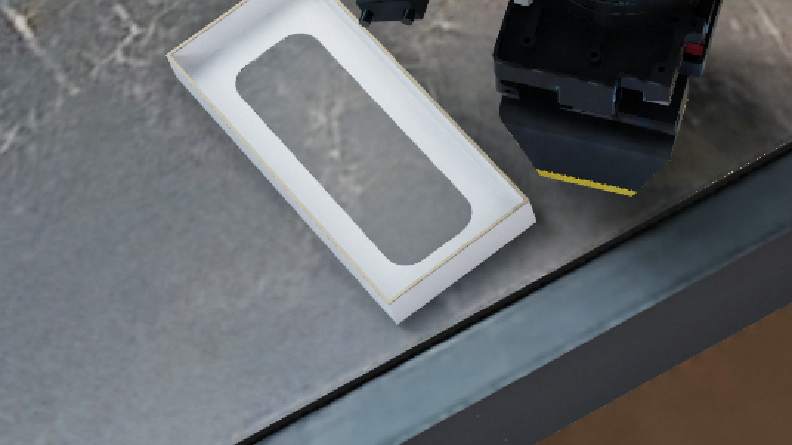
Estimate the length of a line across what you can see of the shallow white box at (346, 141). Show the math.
Actual size ≈ 6.5 cm
Endpoints: (283, 198), (415, 80)
Size in pixels = sqrt((415 - 283)^2 + (198 - 80)^2) = 177 px
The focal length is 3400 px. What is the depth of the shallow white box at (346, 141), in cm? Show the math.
Depth = focal length * actual size / size in pixels = 3400 * 6.5 / 177 = 124.9 cm
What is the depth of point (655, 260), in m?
1.196
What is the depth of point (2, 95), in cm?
129.1
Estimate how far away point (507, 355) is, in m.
1.185
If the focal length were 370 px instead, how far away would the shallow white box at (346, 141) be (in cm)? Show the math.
Depth = focal length * actual size / size in pixels = 370 * 6.5 / 177 = 13.6 cm
